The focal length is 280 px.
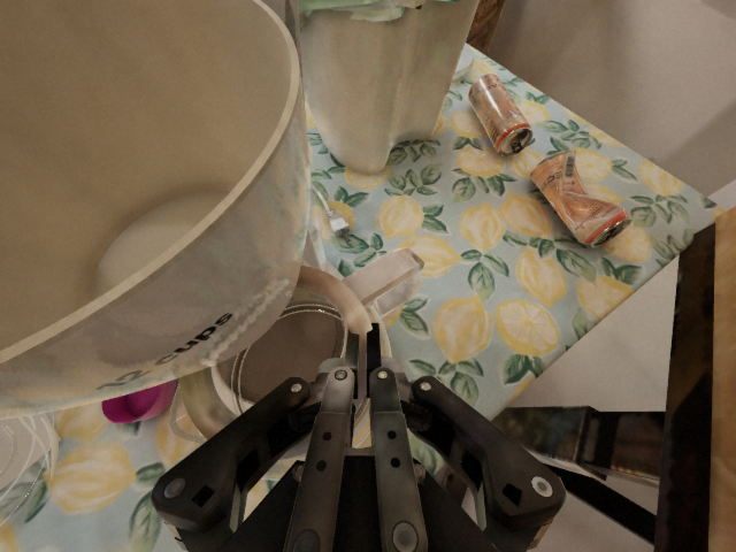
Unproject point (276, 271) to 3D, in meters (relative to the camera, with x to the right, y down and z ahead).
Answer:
(-0.028, -0.001, 0.085)

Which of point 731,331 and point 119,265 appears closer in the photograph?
point 119,265

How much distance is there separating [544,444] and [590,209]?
43.2 centimetres

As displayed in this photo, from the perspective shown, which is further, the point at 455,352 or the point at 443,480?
the point at 443,480

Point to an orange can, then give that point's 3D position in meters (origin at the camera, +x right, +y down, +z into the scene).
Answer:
[589,217], at (0.299, -0.078, 0.372)

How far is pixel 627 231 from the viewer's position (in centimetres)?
41.5

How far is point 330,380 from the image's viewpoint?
121mm

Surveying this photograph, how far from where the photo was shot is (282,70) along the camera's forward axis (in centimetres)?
9.4

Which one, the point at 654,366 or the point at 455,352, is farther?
the point at 654,366

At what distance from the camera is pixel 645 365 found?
1057 millimetres

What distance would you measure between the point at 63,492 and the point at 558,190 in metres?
0.674

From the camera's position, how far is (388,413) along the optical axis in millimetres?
103

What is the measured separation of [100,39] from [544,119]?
2.107ft

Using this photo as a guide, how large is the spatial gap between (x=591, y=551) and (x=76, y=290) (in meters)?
1.343

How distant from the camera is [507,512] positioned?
79 millimetres

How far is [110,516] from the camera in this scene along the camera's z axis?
26.7 cm

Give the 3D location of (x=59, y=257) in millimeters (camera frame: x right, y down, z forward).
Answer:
(-151, -9, 135)

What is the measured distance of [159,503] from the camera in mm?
80
